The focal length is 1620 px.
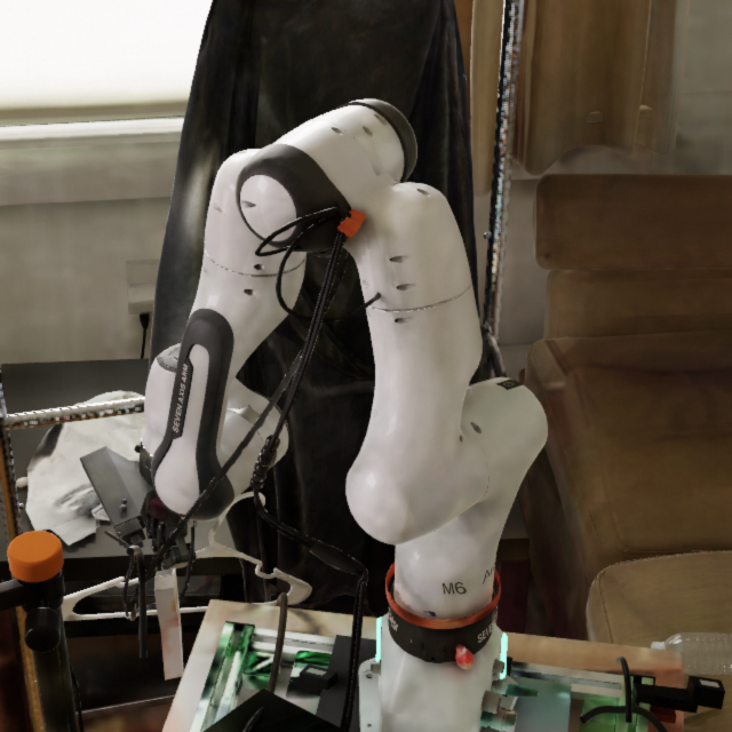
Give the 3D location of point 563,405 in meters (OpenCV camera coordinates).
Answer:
(0.361, 0.072, 2.970)

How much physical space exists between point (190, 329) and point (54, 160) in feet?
4.97

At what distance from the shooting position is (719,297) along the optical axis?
3.15 m

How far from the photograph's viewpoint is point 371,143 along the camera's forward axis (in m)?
1.60

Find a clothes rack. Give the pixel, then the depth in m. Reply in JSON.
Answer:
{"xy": [512, 36], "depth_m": 2.049}

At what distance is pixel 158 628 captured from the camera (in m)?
2.79

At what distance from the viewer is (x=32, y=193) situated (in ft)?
10.39

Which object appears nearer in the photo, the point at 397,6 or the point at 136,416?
the point at 397,6

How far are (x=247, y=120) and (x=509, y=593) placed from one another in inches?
44.96

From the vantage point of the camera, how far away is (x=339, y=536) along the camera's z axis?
2.31 m

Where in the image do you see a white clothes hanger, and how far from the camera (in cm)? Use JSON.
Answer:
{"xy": [220, 550], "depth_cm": 210.4}

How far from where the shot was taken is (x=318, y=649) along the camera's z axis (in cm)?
198.9

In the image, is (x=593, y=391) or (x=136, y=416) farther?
(x=593, y=391)

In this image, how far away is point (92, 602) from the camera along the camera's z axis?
284.2 cm

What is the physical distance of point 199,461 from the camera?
1.77m

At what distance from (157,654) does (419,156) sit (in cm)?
131.9

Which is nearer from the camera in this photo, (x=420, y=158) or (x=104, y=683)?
(x=420, y=158)

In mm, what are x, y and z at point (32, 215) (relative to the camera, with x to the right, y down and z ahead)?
(-676, -305, 3285)

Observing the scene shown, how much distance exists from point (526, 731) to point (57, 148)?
1703 mm
